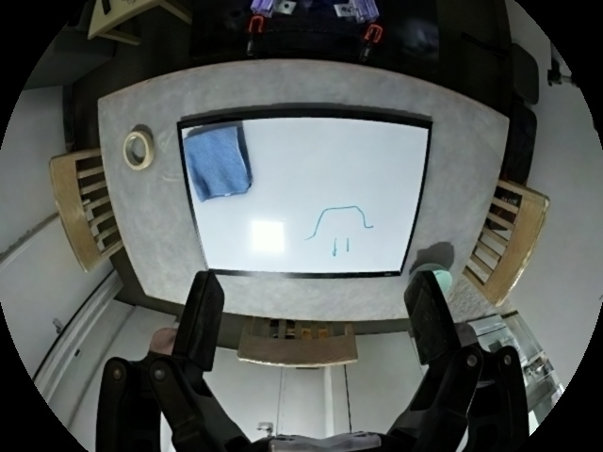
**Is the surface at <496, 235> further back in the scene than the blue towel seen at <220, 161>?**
Yes

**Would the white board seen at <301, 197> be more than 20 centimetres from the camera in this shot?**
Yes

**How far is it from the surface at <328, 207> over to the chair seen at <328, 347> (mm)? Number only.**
505

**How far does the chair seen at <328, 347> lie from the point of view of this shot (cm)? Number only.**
67

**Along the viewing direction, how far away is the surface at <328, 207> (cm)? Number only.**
49

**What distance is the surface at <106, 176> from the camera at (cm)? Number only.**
46

